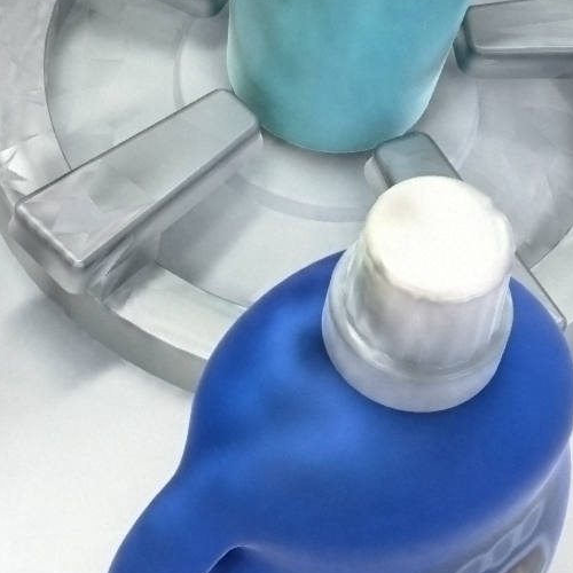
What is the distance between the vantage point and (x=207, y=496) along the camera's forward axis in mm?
361

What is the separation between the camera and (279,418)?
1.169ft

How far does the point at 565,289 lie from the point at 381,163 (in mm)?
40

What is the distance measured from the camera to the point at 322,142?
1.579 feet

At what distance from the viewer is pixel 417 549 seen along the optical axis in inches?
14.28

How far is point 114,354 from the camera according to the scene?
47.3 centimetres

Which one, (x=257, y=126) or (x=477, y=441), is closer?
(x=477, y=441)

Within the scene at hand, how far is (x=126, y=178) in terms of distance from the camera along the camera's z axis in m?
0.462

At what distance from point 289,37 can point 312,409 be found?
117 mm

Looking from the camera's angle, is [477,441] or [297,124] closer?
[477,441]

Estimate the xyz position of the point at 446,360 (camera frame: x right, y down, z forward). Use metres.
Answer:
(0.020, 0.009, 0.346)

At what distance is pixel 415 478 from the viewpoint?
1.165 feet

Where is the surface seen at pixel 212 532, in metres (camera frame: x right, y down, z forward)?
(-0.010, 0.033, 0.362)

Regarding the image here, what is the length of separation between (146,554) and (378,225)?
6.1 cm

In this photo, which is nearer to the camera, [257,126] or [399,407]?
[399,407]

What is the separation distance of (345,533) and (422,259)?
4.2 centimetres

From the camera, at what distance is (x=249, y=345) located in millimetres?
364

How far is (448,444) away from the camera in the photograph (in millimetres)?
356

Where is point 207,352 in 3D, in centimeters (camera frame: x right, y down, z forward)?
(-1.3, 1.1, 46.2)

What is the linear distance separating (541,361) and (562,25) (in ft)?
0.448

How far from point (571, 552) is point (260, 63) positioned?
3.93 inches
